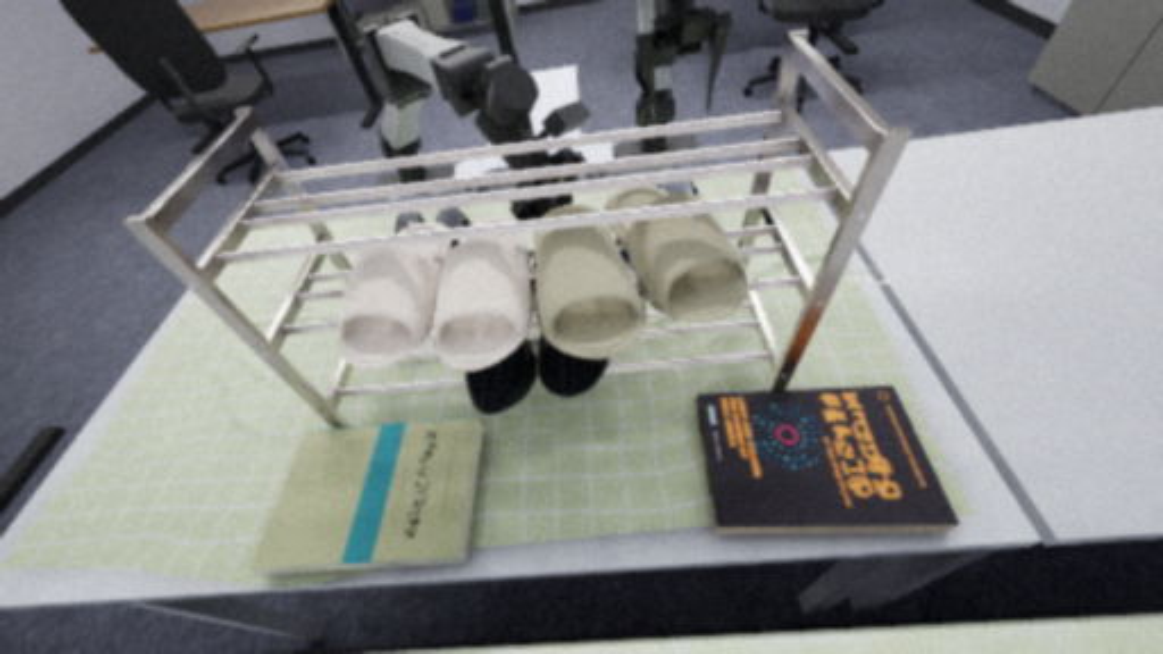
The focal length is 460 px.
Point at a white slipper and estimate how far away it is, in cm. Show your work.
Location: (480, 275)
Endpoints: (436, 300), (533, 300)
Size in pixels = 533 − 436 = 97 px
Physical size ≈ 10.4 cm
Depth = focal length × physical size / size in pixels = 460 × 10.4 / 97 = 49.3 cm
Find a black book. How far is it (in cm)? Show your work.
Location: (755, 453)
Endpoints: (704, 459), (929, 459)
Size in pixels = 929 − 704 = 225 px
Physical size ≈ 25.6 cm
Depth = focal length × physical size / size in pixels = 460 × 25.6 / 225 = 52.3 cm
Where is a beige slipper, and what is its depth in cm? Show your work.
Location: (582, 294)
Endpoints: (536, 291), (639, 291)
Size in pixels = 639 − 536 = 103 px
Physical size ≈ 10.9 cm
Depth = focal length × physical size / size in pixels = 460 × 10.9 / 103 = 48.7 cm
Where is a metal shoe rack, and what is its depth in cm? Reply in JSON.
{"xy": [153, 232], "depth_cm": 40.8}
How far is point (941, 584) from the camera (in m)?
1.09
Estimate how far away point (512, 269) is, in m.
0.50
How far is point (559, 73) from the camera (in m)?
1.49
